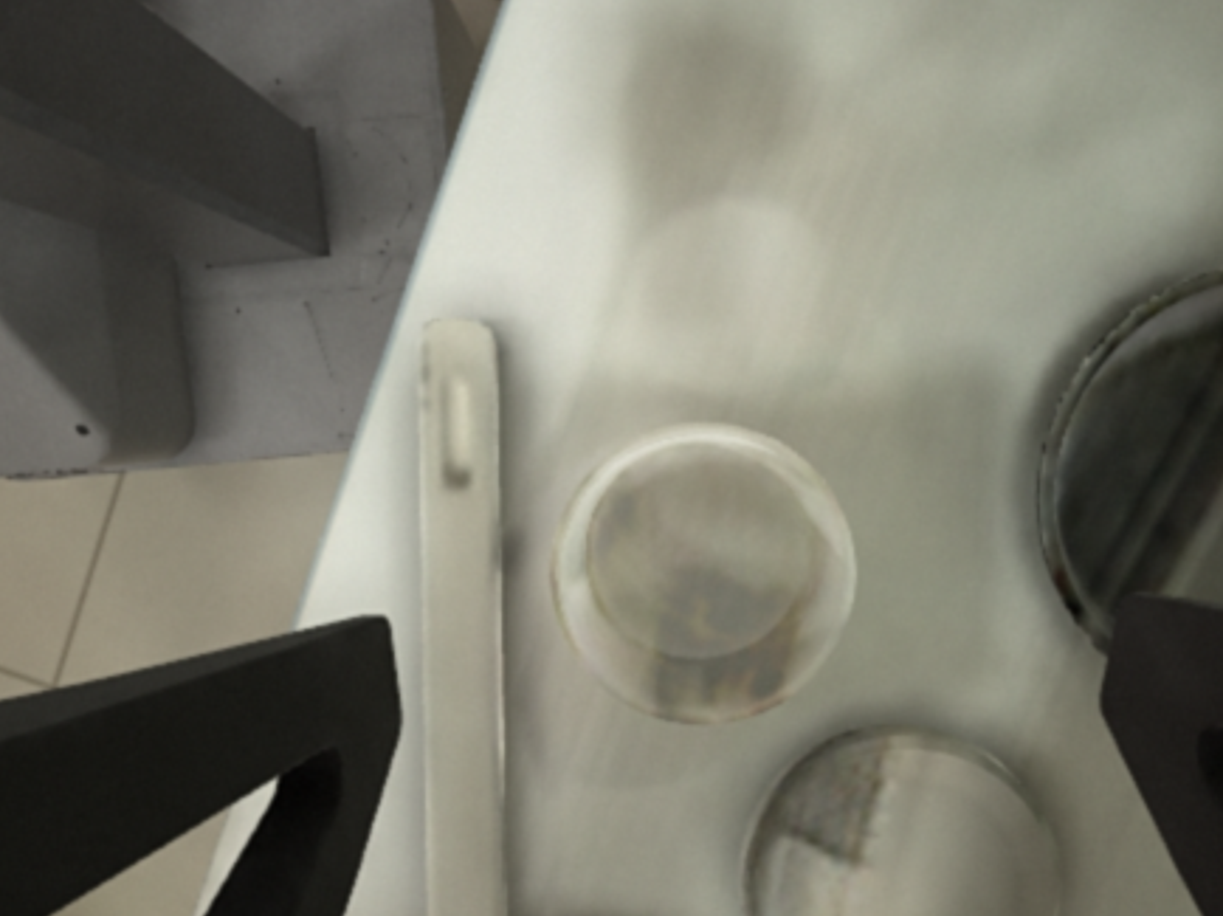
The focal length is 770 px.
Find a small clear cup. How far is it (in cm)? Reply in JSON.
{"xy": [725, 570], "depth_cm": 16.3}
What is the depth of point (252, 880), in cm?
6.3
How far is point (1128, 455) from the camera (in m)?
0.16
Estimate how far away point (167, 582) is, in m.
1.01
